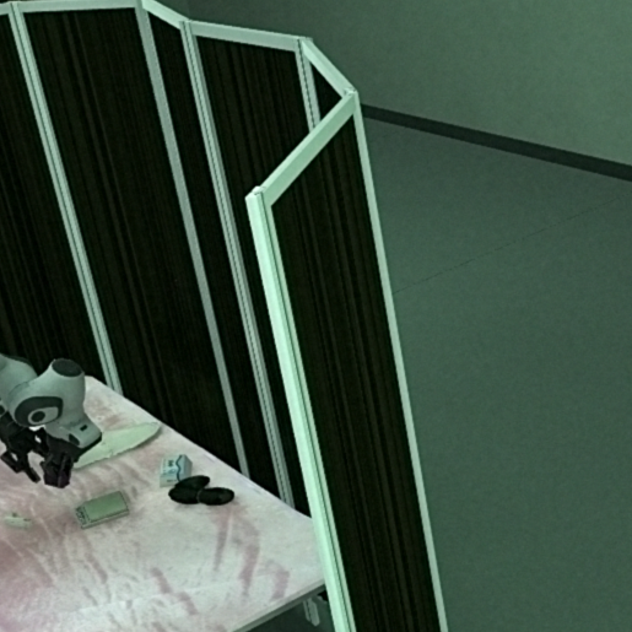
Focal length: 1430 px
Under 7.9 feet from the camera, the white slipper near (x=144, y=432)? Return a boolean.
false
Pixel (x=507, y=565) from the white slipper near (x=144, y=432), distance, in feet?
4 feet
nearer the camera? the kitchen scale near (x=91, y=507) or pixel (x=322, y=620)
the kitchen scale near (x=91, y=507)
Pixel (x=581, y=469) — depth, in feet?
15 feet
